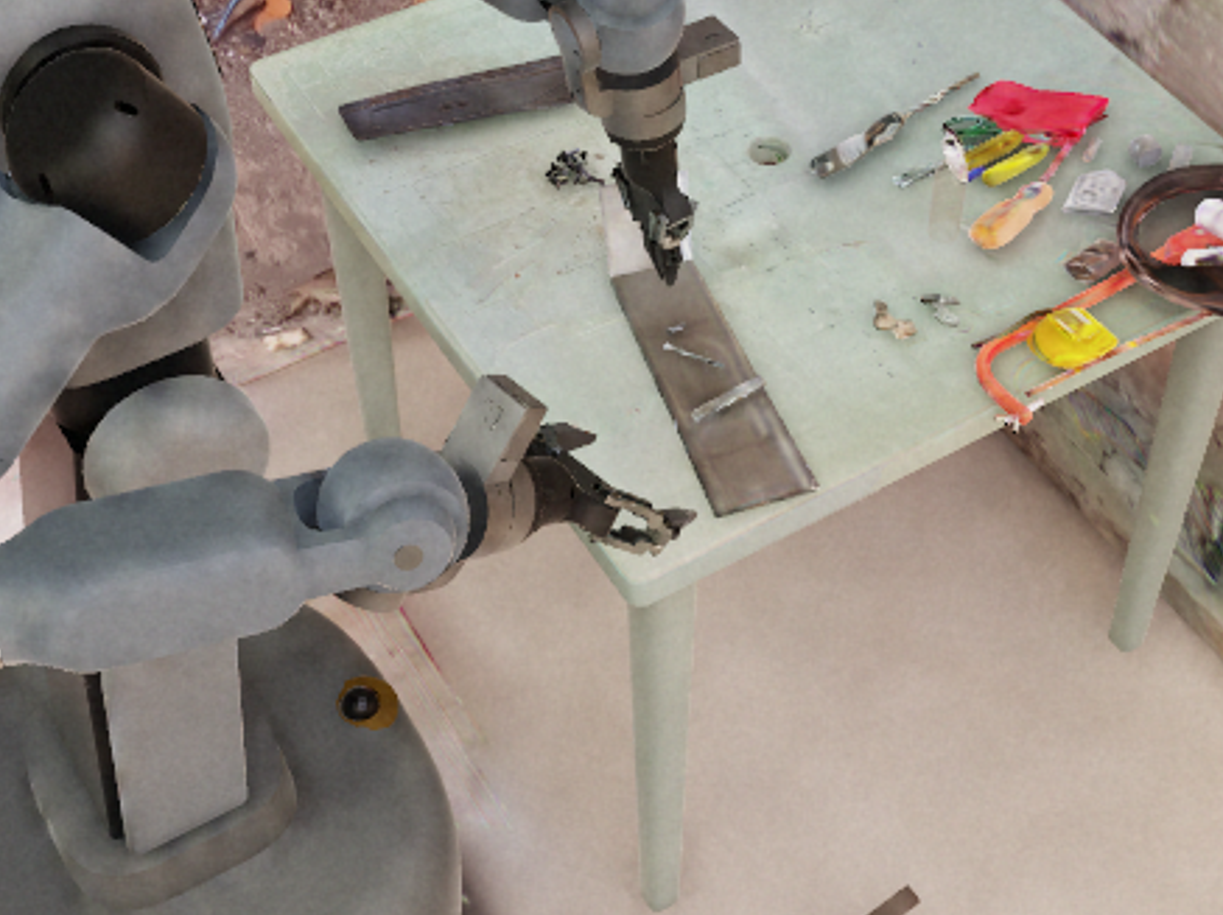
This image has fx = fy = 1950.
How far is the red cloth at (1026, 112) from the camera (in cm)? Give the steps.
True size ≈ 12.4 cm
Edges: (971, 104), (1089, 123)
Apparent size = √((1089 − 971)² + (123 − 104)²) = 120 px
Depth = focal length × true size / apparent size = 1950 × 12.4 / 120 = 201.5 cm
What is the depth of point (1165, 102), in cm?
204.6
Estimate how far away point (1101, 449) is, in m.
2.49
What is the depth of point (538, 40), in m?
2.11
